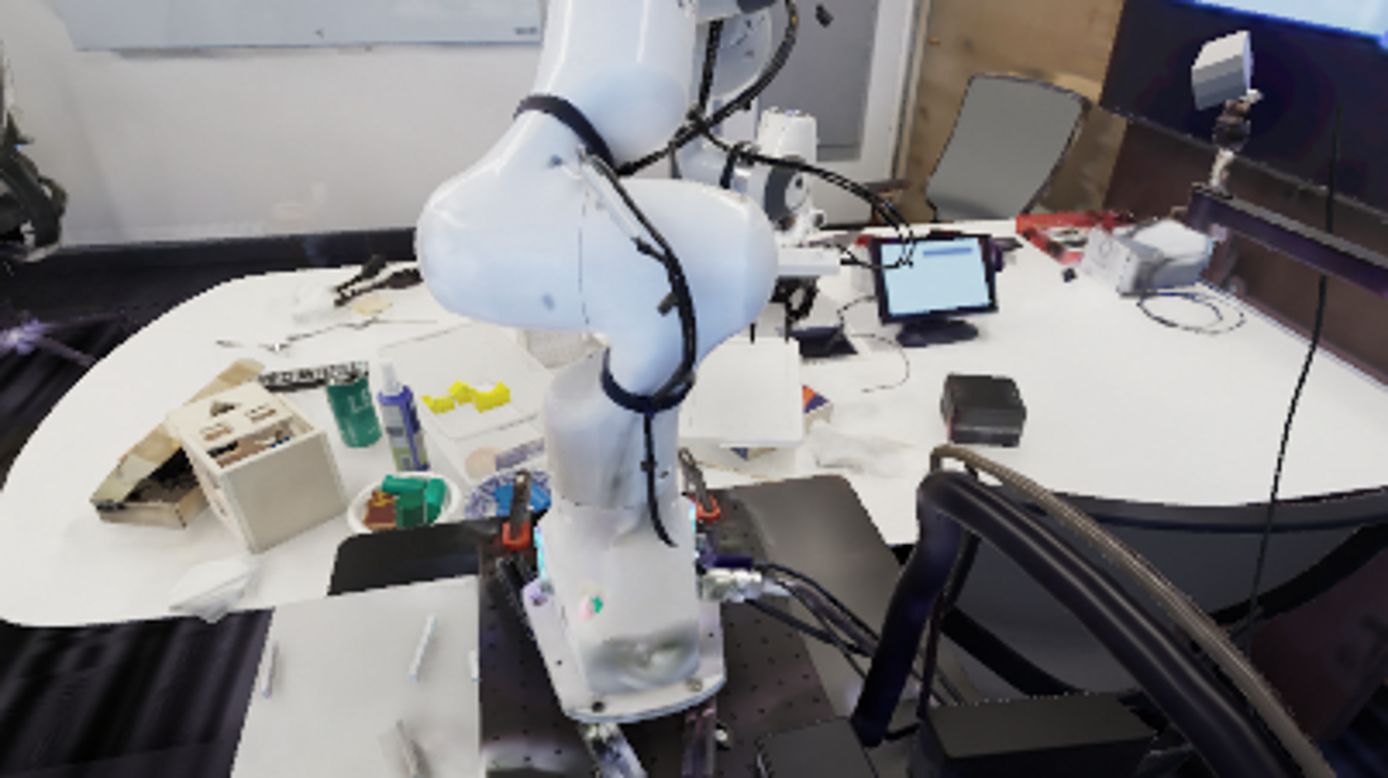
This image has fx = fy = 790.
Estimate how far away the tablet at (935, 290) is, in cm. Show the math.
Real size: about 21.8 cm
Edge pixels: (931, 234), (939, 343)
Apparent size = sqrt((939 - 931)^2 + (343 - 234)^2) = 109 px
Depth = focal length * real size / apparent size = 790 * 21.8 / 109 = 158.0 cm
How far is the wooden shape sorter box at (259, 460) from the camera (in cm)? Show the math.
Real size: about 18.5 cm
Edge pixels: (203, 488), (323, 430)
Apparent size = sqrt((323 - 203)^2 + (488 - 430)^2) = 133 px
Depth = focal length * real size / apparent size = 790 * 18.5 / 133 = 109.9 cm
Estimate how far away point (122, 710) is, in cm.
173.6
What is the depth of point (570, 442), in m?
0.608
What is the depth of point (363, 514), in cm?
113.5
